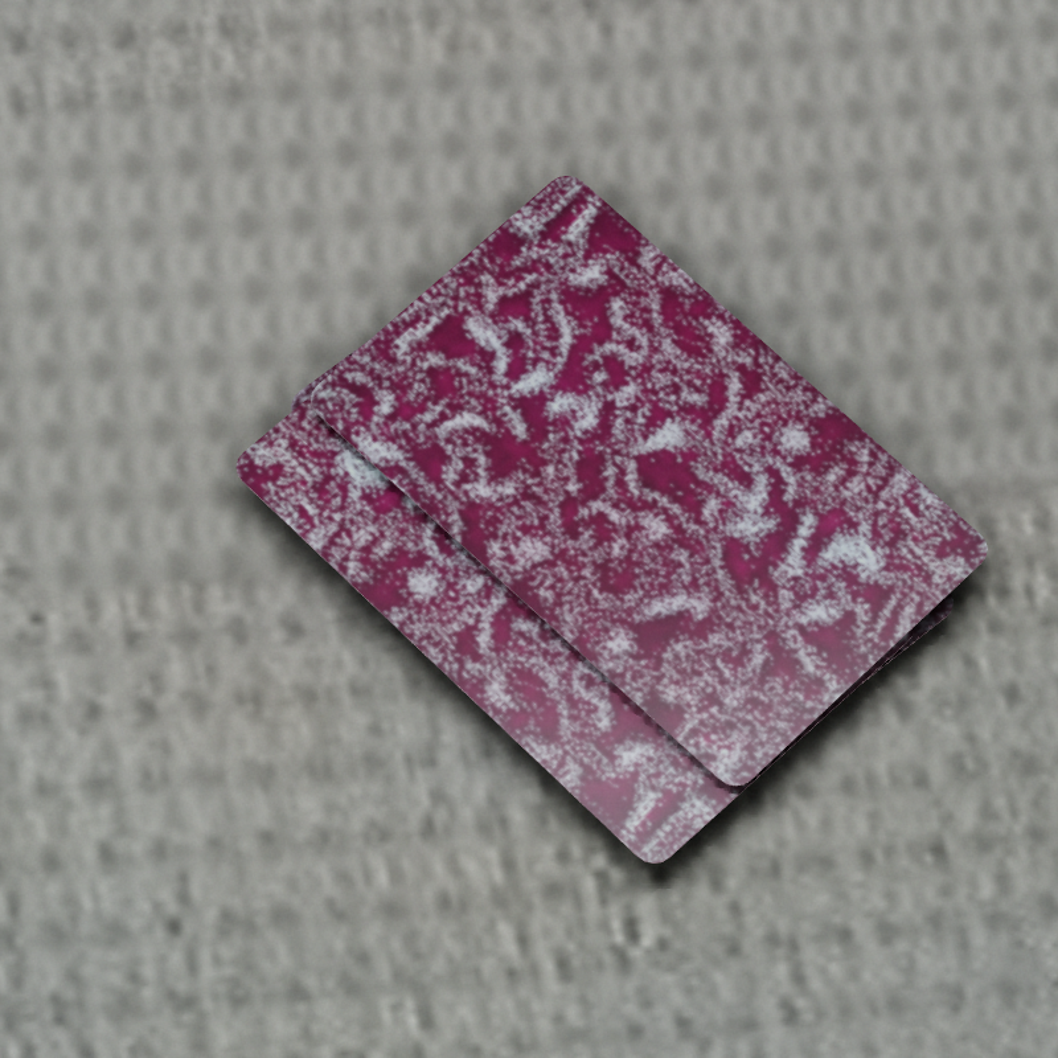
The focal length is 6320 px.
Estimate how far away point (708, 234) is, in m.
0.943
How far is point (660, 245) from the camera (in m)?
0.941
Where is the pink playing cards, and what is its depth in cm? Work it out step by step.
Location: (553, 464)
Edges: (437, 281), (865, 671)
Apparent size = sqrt((865 - 437)**2 + (671 - 281)**2) = 579 px
Real size ~ 8.6 cm
Distance = focal length * real size / apparent size = 6320 * 8.6 / 579 = 93.9 cm
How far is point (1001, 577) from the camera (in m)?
0.923
